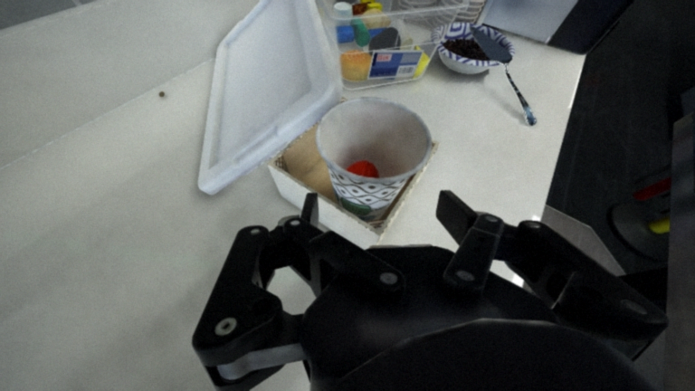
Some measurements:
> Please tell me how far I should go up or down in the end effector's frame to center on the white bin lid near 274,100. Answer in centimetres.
6.3 cm up
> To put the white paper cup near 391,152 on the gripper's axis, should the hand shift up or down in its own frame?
up
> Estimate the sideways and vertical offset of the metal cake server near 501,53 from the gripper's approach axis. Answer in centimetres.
26.2 cm right, 12.9 cm up
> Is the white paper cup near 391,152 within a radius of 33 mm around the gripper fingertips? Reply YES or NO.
NO
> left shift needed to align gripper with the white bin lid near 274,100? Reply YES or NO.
YES
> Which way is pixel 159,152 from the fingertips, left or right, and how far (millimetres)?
269 mm left
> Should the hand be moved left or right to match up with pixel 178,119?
left
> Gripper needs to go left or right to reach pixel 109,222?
left
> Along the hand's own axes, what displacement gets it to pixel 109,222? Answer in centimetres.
28.7 cm left, 6.2 cm down, 7.7 cm forward
